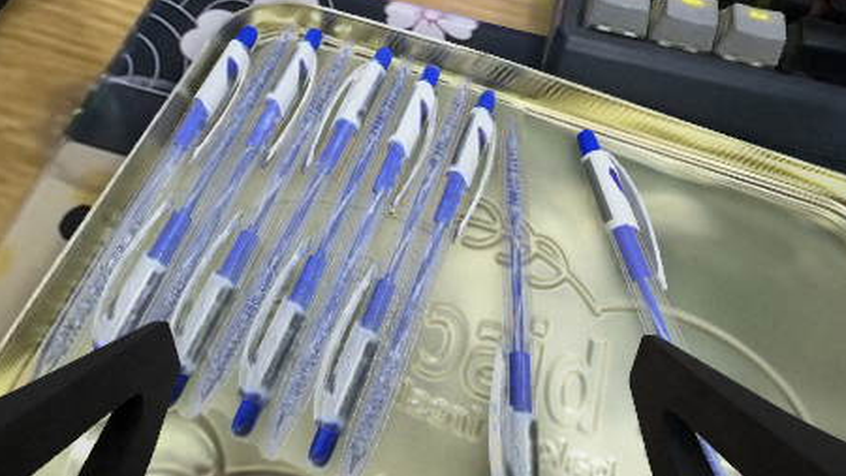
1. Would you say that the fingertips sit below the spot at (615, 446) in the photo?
no
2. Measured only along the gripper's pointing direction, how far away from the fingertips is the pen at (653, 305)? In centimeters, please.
4.3 cm
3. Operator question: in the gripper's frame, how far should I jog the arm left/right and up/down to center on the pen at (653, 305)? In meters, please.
right: 0.075 m, then down: 0.022 m
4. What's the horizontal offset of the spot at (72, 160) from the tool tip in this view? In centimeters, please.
left: 12.2 cm
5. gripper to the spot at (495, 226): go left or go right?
right
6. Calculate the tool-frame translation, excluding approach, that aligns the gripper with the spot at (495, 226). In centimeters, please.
right: 2.9 cm, then down: 1.0 cm
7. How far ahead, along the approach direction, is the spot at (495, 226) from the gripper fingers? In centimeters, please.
7.0 cm
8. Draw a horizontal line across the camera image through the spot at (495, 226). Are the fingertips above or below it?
below
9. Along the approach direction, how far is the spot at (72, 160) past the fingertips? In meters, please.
0.085 m
